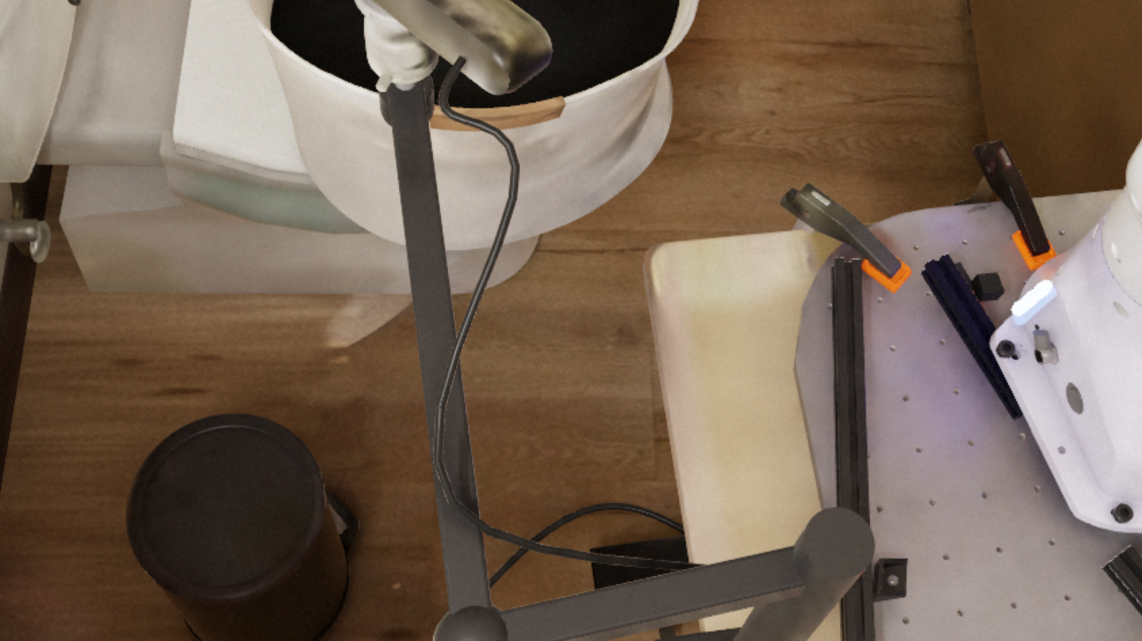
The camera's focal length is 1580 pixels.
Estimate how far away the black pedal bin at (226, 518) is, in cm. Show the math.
Actual size ≈ 19.0 cm
Opposite edges: (166, 595), (322, 479)
Size in the image = sqrt((322 - 166)^2 + (595 - 479)^2) = 194 px
Depth = focal length * actual size / size in the image = 1580 * 19.0 / 194 = 154.7 cm
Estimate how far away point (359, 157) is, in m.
1.456
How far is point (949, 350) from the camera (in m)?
1.206
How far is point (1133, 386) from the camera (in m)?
1.073
